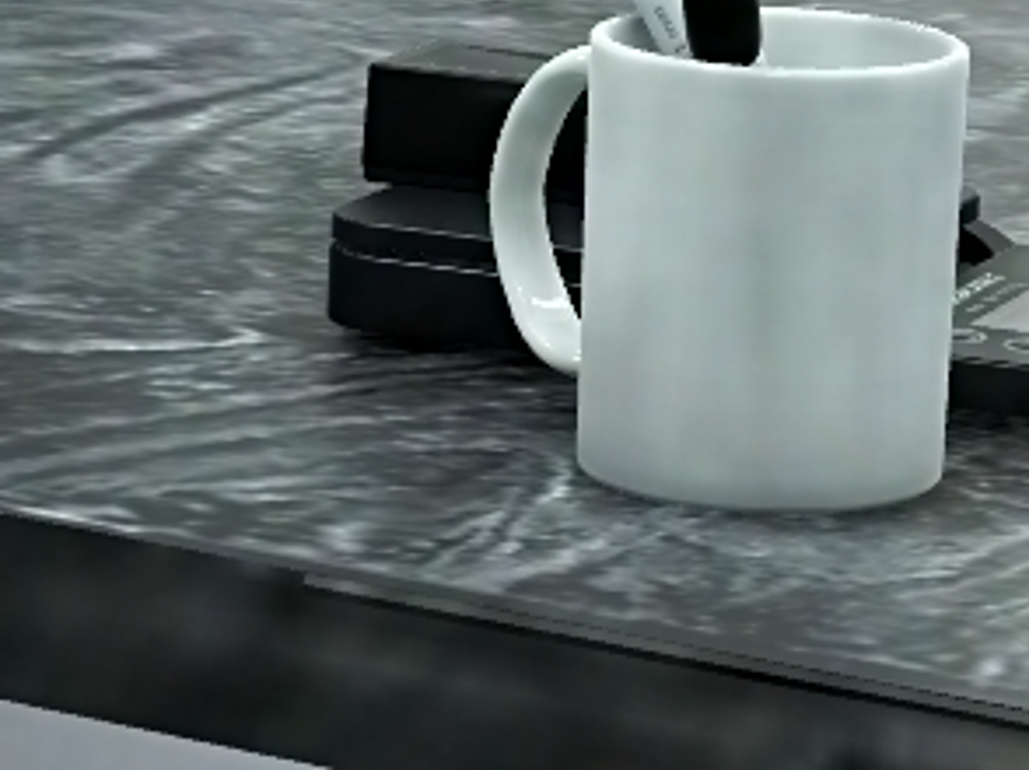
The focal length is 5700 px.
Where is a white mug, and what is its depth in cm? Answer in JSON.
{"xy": [810, 166], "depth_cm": 119.2}
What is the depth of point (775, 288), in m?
1.196
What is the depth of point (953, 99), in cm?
121.6
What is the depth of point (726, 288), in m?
1.196
